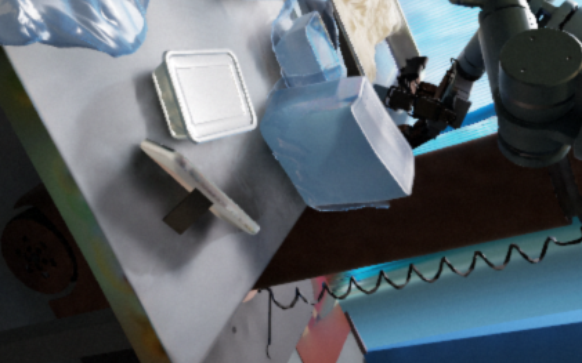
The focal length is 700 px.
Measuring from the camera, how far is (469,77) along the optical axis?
1020 mm

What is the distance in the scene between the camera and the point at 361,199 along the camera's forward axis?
3.102 ft

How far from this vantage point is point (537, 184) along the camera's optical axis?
974 millimetres

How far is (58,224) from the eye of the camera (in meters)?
1.09

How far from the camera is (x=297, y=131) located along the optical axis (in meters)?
0.89

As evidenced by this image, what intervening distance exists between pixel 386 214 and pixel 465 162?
140mm

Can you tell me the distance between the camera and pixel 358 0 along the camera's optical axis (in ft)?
3.96

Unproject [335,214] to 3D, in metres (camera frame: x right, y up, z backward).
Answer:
(0.070, -0.052, -1.112)

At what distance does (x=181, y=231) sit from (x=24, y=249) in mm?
543

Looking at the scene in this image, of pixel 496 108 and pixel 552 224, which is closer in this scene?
pixel 496 108

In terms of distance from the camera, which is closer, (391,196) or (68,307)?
(391,196)

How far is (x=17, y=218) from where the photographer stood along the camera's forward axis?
1.13 meters

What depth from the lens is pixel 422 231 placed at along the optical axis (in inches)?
41.67

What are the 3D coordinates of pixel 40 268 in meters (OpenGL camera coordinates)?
(-0.413, -0.144, -1.136)

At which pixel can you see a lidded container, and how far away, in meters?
[163,97], 0.733 meters

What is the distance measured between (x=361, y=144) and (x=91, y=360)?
64.3 centimetres

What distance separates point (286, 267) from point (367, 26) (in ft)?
1.48

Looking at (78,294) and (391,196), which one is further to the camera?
(78,294)
